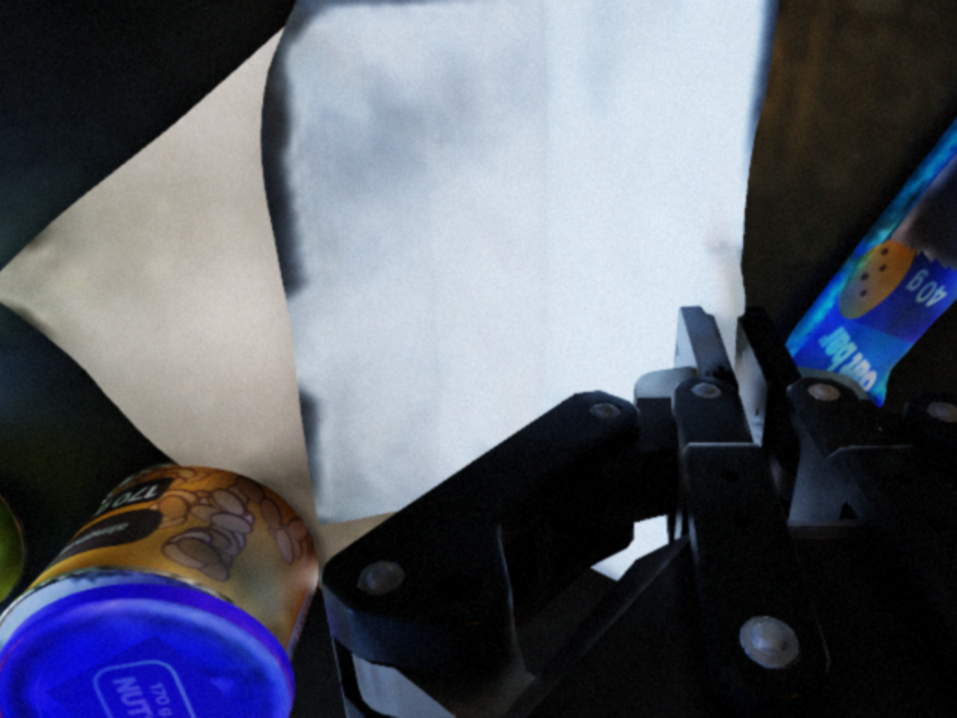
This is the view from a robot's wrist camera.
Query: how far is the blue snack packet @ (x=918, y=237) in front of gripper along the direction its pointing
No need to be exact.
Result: 8 centimetres
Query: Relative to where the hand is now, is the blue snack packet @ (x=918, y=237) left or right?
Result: right
